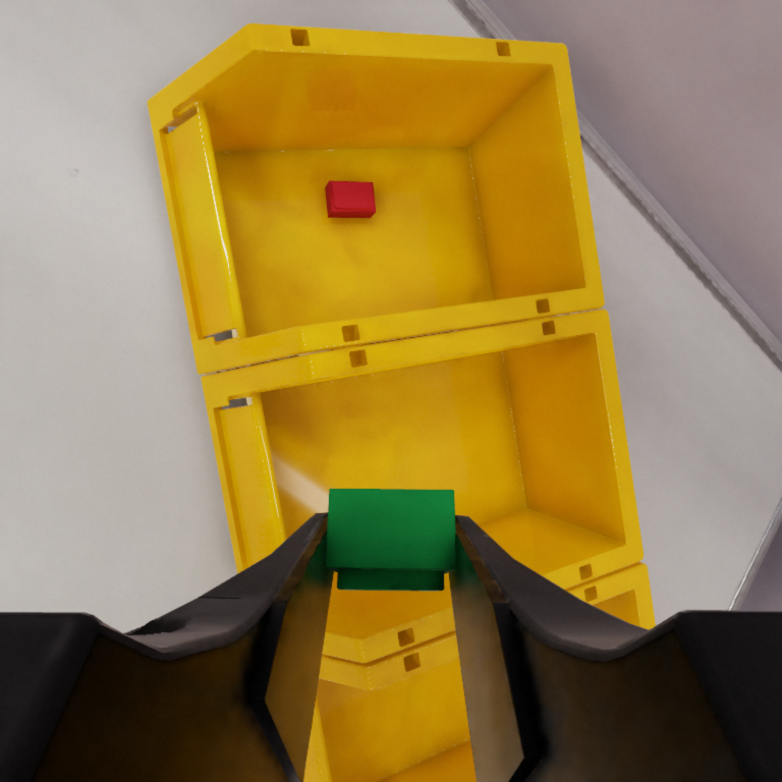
The tiny red toy brick located at (x=364, y=197) is approximately 2 centimetres in width.
Seen from the camera, the yellow bin located at (x=469, y=178) lies at a depth of 30 centimetres.
